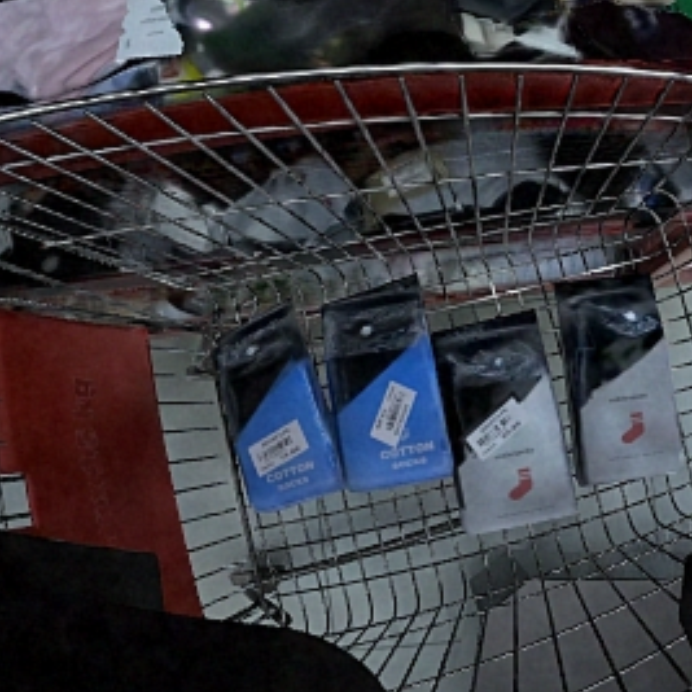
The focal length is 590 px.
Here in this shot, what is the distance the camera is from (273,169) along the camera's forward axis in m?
0.615

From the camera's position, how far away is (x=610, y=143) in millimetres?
586

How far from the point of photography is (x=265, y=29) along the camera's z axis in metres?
0.276

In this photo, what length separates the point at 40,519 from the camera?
1.185ft

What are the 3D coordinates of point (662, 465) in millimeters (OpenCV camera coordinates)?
(261, 105, 443)

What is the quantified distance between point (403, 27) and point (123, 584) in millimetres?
279

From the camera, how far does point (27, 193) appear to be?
0.628 m

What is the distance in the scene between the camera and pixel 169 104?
1.011 ft

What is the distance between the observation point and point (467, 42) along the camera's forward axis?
0.278m

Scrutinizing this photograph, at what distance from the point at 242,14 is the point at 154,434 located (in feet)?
1.117

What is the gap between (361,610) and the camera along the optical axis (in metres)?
0.991

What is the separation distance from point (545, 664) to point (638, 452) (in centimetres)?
45.2

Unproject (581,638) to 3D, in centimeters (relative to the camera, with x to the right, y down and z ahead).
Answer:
(31.5, 42.0, 72.1)

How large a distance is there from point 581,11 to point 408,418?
349mm
